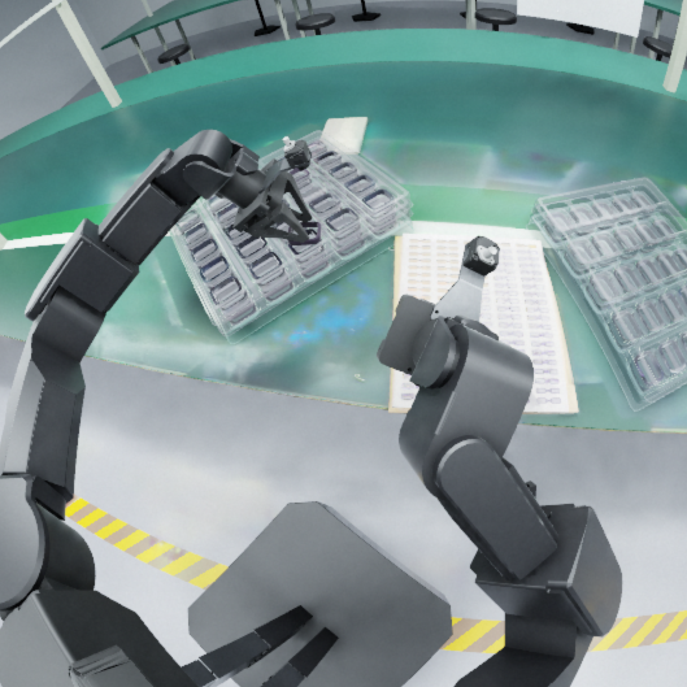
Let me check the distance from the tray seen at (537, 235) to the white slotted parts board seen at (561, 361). 23.9cm
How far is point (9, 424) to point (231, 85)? 131.8cm
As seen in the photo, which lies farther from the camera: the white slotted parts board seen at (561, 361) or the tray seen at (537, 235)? The tray
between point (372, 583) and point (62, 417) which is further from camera Point (372, 583)
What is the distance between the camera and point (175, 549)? 126.7cm
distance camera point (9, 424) 31.3cm
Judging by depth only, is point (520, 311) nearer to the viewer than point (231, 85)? Yes
